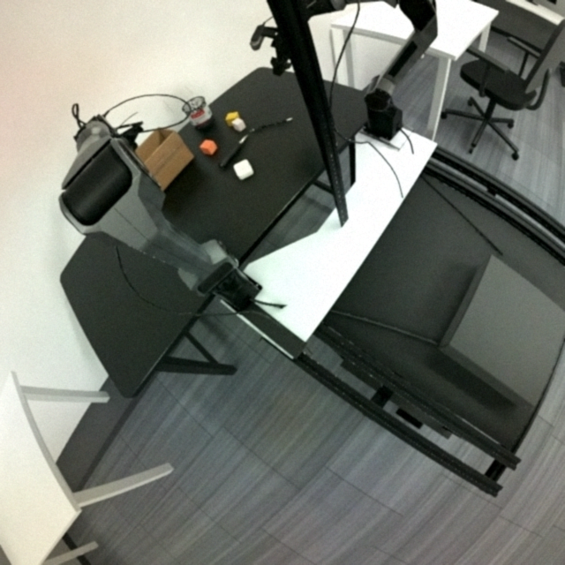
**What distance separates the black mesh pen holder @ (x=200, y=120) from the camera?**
837 mm

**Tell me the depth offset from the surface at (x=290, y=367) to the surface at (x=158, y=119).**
-447 mm

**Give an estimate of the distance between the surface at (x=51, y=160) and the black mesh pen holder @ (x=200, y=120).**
526 mm

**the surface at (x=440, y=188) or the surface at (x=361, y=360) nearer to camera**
the surface at (x=361, y=360)

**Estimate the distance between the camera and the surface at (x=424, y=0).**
266 mm

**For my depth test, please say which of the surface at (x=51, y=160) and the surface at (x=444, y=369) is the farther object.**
the surface at (x=51, y=160)

